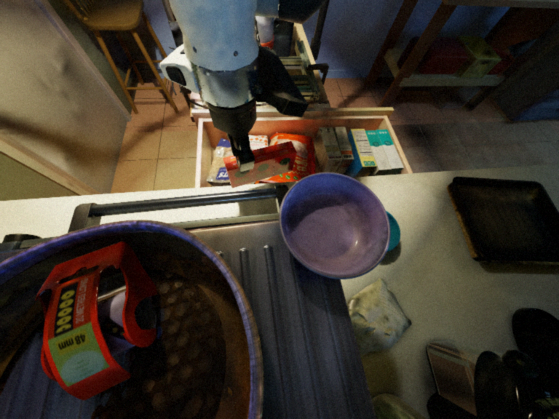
<question>Between the light purple bowl near column 350, row 225 and the red tape holder near column 78, row 353, what's the distance?</question>
<answer>roughly 260 mm</answer>
<question>Looking at this photo, is the black tray near column 528, row 212 farther from the camera than the wooden stool near column 94, row 20? Yes or no?</question>
<answer>no</answer>
<question>need distance the surface at column 143, row 217 to the surface at column 512, row 178</question>
<answer>roughly 1101 mm</answer>
<question>The surface at column 143, row 217 is less than 670 mm from camera, true? Yes or no?</question>
<answer>yes</answer>
<question>Determine the distance from the wooden stool near column 94, row 20 to the black tray near column 528, row 212.</question>
<answer>roughly 2314 mm</answer>
<question>Distance of the red tape holder near column 78, row 353 from the lens?</question>
<answer>roughly 132 mm</answer>
<question>How far away does the surface at column 30, row 54 sit from the point where this was shot?</question>
<answer>roughly 994 mm</answer>
